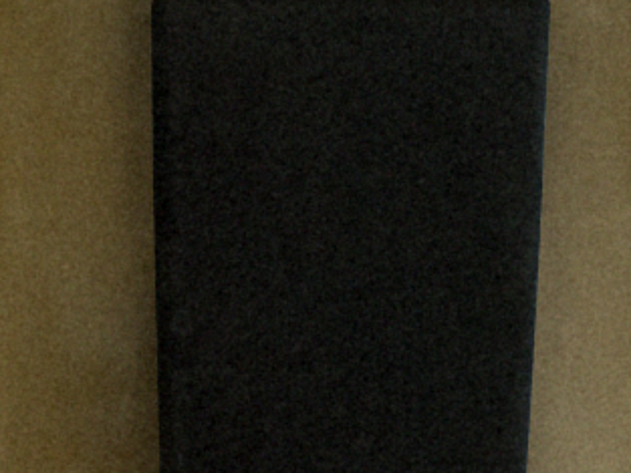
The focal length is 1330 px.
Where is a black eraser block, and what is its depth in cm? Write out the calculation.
Pixel: (377, 168)
Opposite edges: (157, 341), (534, 341)
Apparent size = 534 - 157 = 377 px
True size ≈ 4.9 cm
Depth = focal length × true size / apparent size = 1330 × 4.9 / 377 = 17.3 cm
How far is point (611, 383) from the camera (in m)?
0.205
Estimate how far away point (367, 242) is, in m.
0.169
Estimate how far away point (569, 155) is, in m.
0.196
